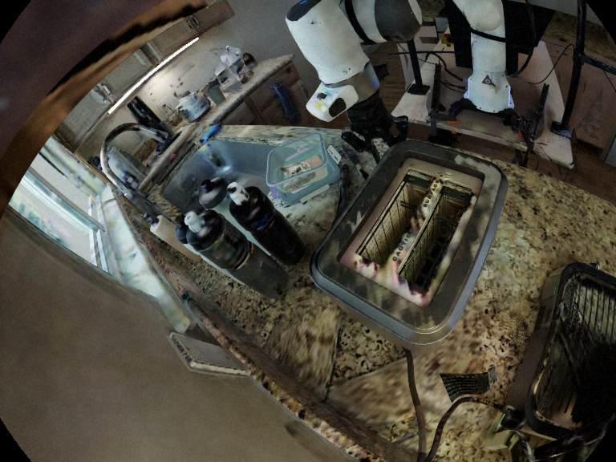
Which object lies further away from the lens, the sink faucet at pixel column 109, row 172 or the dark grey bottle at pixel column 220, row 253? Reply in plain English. Between the dark grey bottle at pixel column 220, row 253 and the sink faucet at pixel column 109, row 172, the one that lies farther from the camera is the sink faucet.
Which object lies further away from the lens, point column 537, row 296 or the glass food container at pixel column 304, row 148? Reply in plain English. Between the glass food container at pixel column 304, row 148 and point column 537, row 296, the one that lies farther from the camera is the glass food container at pixel column 304, row 148.
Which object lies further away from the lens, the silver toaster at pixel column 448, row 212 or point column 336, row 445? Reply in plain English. Between point column 336, row 445 and the silver toaster at pixel column 448, row 212, the one that lies farther from the camera is the silver toaster at pixel column 448, row 212.
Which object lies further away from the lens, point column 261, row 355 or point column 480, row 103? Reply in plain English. Between point column 480, row 103 and point column 261, row 355, the one that lies farther from the camera is point column 480, row 103.
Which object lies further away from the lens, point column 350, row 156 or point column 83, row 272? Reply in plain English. Between point column 83, row 272 and point column 350, row 156, the one that lies farther from the camera is point column 350, row 156.
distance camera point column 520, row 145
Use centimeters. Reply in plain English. Point column 520, row 145 lies at roughly 53.3 cm from the camera.
